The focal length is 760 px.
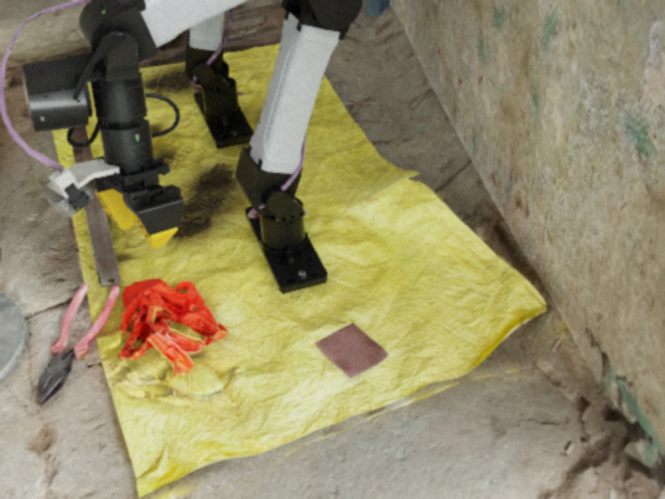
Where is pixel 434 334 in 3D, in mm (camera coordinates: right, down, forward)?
(128, 107, 958)

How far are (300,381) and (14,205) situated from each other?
640mm

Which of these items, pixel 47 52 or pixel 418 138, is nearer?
pixel 418 138

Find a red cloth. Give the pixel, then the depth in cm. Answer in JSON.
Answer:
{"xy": [178, 346], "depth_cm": 93.2}

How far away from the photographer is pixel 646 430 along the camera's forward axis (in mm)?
772

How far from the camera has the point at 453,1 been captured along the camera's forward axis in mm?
1239

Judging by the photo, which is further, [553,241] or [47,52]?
[47,52]

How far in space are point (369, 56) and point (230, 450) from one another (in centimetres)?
100.8

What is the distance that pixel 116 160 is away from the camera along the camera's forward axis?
876 millimetres

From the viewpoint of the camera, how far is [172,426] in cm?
85.8

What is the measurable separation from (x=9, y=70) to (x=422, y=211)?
3.101 ft

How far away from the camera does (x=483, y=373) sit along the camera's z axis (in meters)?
0.92

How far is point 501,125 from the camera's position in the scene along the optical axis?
1.08 m

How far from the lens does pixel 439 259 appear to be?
1.05 meters

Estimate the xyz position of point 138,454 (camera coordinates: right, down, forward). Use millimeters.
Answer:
(-215, 226, 842)

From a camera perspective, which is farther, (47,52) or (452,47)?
(47,52)

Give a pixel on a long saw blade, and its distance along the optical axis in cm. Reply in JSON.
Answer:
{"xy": [104, 256], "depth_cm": 111.9}

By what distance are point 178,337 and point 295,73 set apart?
35.4cm

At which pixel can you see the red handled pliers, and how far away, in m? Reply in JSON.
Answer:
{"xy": [62, 361], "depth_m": 0.963}

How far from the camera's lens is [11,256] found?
1153 mm
